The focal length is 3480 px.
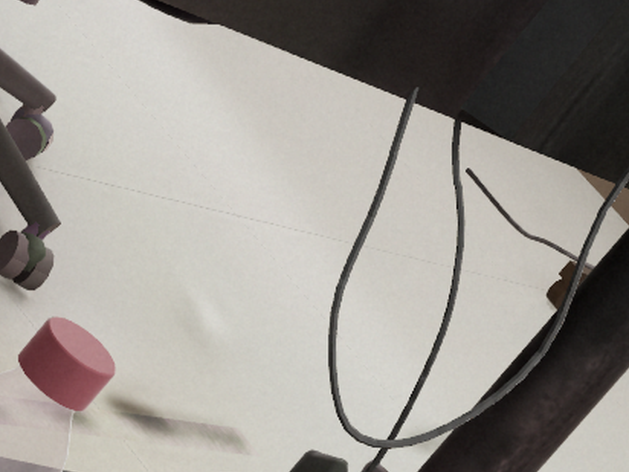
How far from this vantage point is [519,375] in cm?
186.7

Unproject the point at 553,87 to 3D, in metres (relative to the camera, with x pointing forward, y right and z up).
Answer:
(1.814, 0.125, 0.077)

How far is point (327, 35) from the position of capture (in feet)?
5.640

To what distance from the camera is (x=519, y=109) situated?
1.820 m

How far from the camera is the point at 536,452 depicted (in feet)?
6.220

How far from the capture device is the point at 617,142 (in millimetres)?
1887

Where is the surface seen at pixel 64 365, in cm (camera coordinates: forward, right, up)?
(125.3, -9.0, -4.7)

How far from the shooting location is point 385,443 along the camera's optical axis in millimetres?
1850

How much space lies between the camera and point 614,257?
73.66 inches

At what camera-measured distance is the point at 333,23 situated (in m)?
1.715
